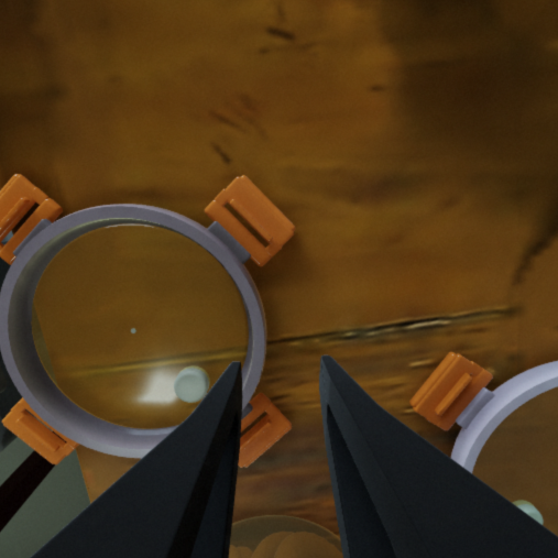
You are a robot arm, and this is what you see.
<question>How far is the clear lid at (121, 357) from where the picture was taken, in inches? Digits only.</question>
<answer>6.1</answer>
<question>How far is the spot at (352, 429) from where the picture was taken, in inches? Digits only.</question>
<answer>2.8</answer>
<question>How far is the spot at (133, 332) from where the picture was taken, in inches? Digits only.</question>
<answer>6.0</answer>
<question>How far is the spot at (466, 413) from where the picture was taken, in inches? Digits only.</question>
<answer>6.4</answer>
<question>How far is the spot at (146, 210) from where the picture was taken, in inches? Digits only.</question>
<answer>5.1</answer>
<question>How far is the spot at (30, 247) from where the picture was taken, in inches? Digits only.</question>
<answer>5.3</answer>
